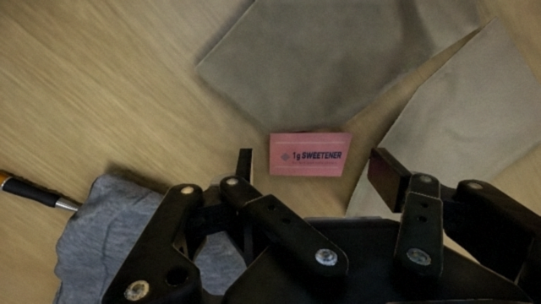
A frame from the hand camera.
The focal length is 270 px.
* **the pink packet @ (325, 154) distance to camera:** 19.8 cm.
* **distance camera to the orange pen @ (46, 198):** 20.2 cm.
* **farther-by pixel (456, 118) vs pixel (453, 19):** 3.5 cm.
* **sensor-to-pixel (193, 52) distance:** 17.4 cm.
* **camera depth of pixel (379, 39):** 17.1 cm.
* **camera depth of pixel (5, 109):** 18.4 cm.
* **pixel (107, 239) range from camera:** 17.6 cm.
